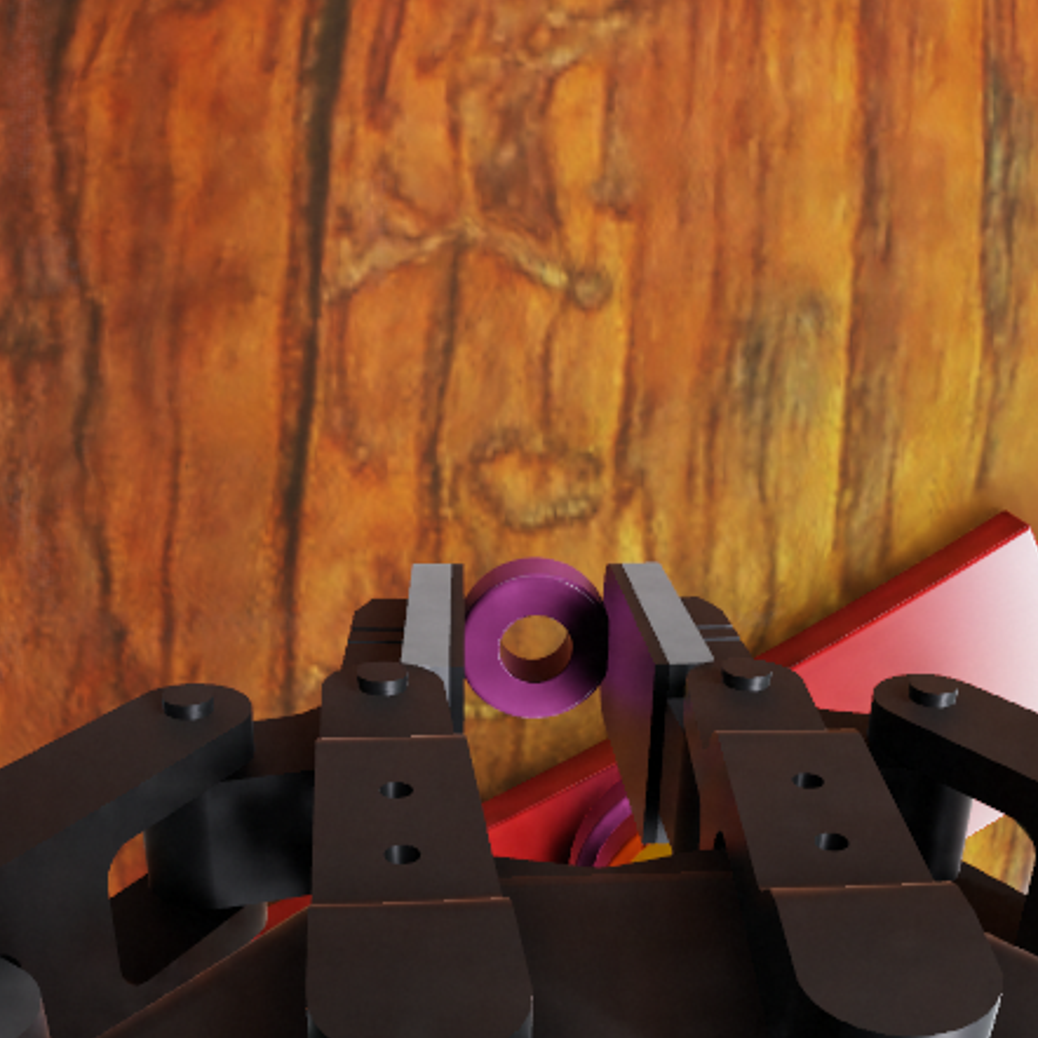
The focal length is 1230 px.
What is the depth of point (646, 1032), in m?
0.07
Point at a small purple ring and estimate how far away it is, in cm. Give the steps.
Location: (571, 658)
Edge pixels: (536, 557), (536, 718)
Span in pixels = 718 − 557 = 161 px
Real span ≈ 2.1 cm
Depth = focal length × real span / span in pixels = 1230 × 2.1 / 161 = 16.0 cm
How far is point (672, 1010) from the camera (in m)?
0.07
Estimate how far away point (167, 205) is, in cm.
22.1
